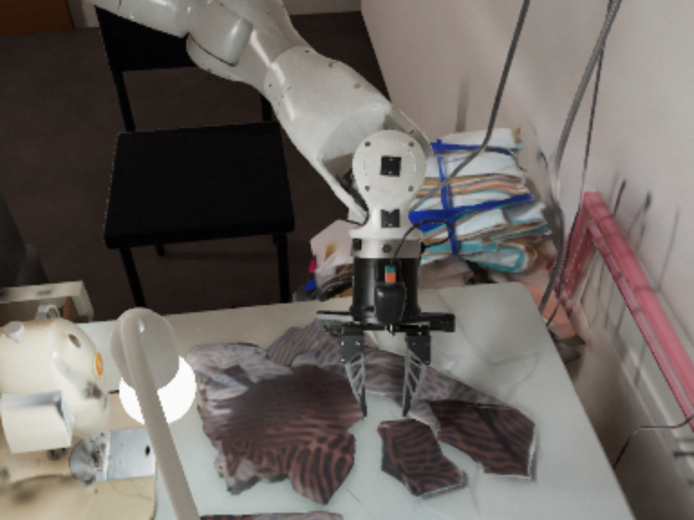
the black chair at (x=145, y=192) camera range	61.0 inches.
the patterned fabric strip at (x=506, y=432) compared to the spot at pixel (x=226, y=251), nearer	The patterned fabric strip at (x=506, y=432).
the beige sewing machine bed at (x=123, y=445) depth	30.7 inches.
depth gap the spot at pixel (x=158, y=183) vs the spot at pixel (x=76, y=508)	33.4 inches.
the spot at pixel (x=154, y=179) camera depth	62.3 inches.
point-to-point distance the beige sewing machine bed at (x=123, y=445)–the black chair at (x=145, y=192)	34.6 inches.
